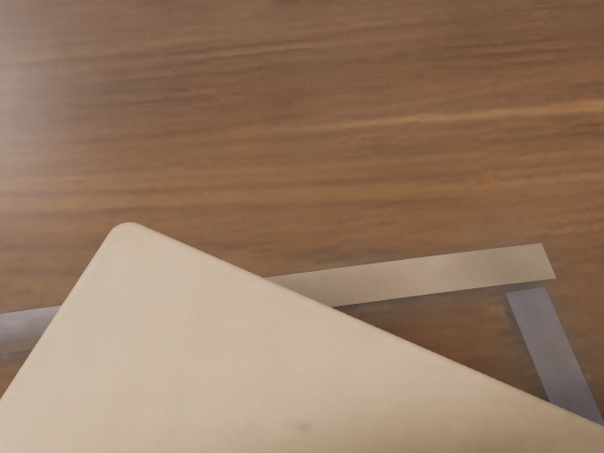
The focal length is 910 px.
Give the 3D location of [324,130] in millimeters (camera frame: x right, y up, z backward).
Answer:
(10, 44, -415)

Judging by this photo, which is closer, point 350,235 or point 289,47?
point 350,235

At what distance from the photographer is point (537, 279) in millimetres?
385

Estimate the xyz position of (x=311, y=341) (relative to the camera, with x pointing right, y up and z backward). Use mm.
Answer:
(2, -29, -233)

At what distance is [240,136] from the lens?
407 mm

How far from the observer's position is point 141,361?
0.224m

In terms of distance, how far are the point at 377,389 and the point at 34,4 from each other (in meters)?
0.299

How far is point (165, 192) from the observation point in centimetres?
38.6

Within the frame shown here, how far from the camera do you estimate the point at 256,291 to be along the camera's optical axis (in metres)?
0.239

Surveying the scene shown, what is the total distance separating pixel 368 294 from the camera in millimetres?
372

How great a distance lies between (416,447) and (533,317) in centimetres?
16.7

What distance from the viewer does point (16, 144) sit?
39.1cm

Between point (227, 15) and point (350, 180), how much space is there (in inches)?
4.46

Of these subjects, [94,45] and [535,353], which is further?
[94,45]

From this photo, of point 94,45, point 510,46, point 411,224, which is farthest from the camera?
point 510,46

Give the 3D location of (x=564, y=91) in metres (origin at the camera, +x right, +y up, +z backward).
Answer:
(0.124, 0.065, -0.444)

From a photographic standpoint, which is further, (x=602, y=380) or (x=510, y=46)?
(x=510, y=46)

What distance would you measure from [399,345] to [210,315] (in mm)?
49

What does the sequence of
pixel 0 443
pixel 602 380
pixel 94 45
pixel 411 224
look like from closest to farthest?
1. pixel 0 443
2. pixel 602 380
3. pixel 411 224
4. pixel 94 45

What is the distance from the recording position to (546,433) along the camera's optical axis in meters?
0.228

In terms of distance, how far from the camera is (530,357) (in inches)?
14.38

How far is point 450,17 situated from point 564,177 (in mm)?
104

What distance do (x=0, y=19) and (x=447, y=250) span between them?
0.239 metres
